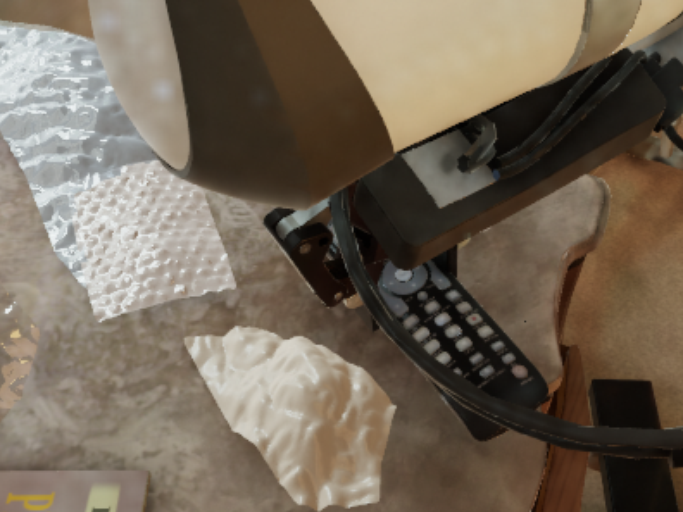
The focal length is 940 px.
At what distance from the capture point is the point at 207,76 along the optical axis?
8.38 inches

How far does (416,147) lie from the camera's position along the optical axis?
13.92 inches

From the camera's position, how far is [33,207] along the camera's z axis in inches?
25.66

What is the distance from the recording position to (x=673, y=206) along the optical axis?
144.3cm

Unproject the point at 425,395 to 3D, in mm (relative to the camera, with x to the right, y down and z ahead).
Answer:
(49, 81, 546)

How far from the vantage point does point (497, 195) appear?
345 mm

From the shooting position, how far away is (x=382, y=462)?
1.700 ft

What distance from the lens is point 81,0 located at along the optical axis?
1394 mm

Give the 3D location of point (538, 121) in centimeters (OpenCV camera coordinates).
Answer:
(7.7, -5.2, 36.0)

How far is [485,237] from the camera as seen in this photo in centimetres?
62.7

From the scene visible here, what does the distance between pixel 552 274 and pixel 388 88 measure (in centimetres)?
40.0

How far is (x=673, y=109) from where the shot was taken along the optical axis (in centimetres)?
38.1

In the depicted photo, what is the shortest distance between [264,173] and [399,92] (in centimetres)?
3.8

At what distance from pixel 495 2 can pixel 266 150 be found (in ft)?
0.222

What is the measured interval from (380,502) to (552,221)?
0.238 meters

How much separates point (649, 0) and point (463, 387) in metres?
0.120

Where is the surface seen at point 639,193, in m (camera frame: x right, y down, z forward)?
(0.473, -0.099, 1.462)
